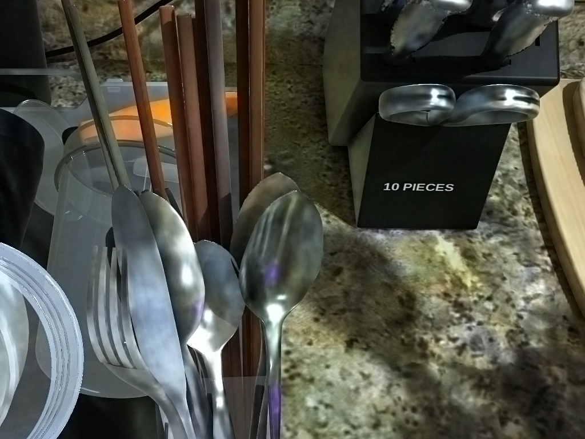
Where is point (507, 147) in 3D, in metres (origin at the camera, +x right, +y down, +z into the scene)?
(0.188, -0.063, 0.705)

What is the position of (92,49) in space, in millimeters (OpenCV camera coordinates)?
(-184, -156, 744)

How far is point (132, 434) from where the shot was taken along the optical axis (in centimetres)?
48.5

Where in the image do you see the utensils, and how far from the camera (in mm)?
[297,227], 345 mm

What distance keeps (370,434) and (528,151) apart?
1.025 feet

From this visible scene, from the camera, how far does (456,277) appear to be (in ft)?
1.990

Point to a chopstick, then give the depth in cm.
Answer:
(224,230), 37.2 cm

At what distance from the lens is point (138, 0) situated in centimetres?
70.7

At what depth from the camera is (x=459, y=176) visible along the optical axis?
0.592 metres

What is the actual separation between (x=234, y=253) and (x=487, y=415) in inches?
10.10

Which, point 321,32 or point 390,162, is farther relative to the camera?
point 321,32

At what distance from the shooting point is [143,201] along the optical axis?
328 mm

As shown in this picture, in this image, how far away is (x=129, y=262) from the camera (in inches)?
12.22

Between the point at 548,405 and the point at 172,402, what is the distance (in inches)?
11.96

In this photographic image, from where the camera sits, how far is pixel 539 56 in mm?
517

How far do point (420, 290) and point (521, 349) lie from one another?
0.272ft

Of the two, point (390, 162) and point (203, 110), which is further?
point (390, 162)

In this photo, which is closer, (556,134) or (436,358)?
(436,358)

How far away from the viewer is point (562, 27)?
2.445 ft

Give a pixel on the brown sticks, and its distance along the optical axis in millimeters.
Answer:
[256,28], 332 millimeters
